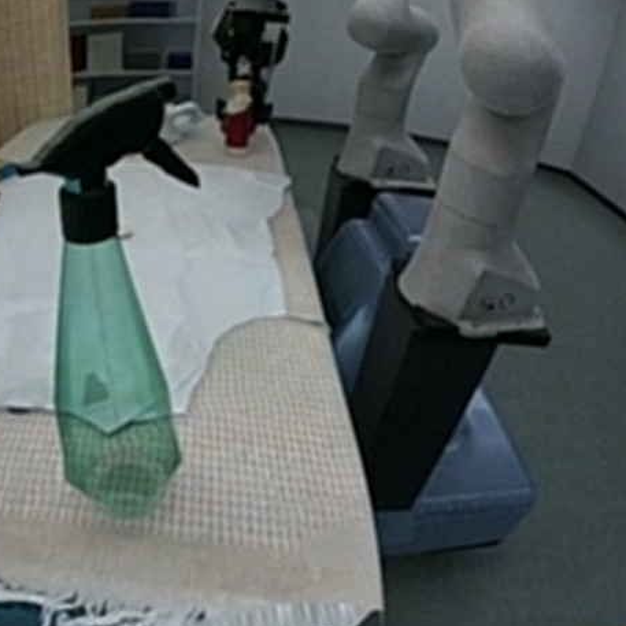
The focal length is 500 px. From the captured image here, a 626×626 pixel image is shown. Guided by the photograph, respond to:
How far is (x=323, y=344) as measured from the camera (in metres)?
0.586

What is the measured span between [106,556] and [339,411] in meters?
0.266

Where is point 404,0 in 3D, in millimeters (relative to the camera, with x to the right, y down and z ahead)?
(185, -605, 835)

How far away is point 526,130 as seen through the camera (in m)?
0.558

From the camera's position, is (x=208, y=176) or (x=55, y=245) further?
(x=208, y=176)

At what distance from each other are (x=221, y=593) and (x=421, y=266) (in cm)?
47.7

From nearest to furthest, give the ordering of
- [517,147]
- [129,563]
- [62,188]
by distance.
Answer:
[62,188]
[129,563]
[517,147]

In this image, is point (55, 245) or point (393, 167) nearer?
point (55, 245)

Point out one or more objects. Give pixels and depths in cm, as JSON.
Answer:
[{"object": "translucent green container", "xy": [133, 476], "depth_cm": 31.6}]

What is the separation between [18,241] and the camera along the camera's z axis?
683 mm

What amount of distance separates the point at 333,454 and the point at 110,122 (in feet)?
1.130

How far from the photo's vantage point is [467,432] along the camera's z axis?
44.11 inches

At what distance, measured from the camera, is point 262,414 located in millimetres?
479

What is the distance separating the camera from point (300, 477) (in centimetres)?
42.5

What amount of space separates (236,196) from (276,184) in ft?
0.363

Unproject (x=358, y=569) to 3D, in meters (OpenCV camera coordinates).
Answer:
(0.039, 0.200, 0.359)

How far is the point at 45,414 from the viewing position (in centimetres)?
43.0

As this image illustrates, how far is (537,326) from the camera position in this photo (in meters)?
0.674
